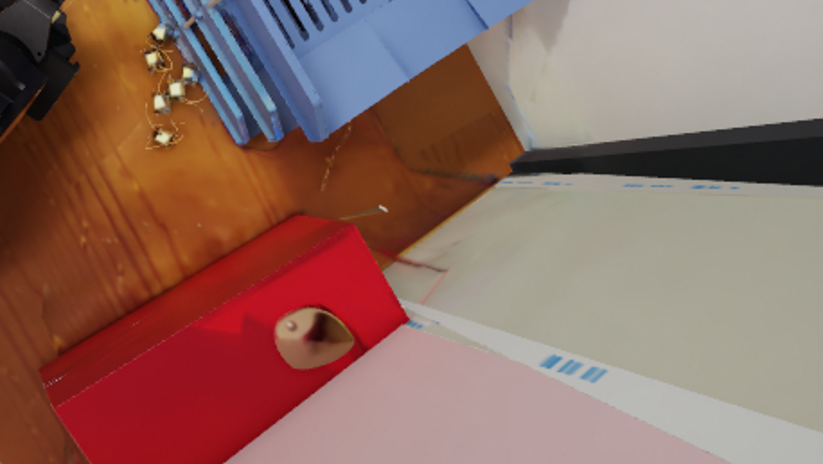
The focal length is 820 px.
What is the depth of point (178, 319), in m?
0.67
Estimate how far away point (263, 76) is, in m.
0.71
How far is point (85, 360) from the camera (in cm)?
69.4
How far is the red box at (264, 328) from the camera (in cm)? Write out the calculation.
Actual size ~ 26.9 cm
Edge pixels: (81, 451), (372, 257)
Size in pixels = sqrt((372 - 81)**2 + (451 - 257)**2) = 350 px
Distance from the camera = focal length * actual size / size in pixels = 820 * 26.9 / 350 = 63.0 cm
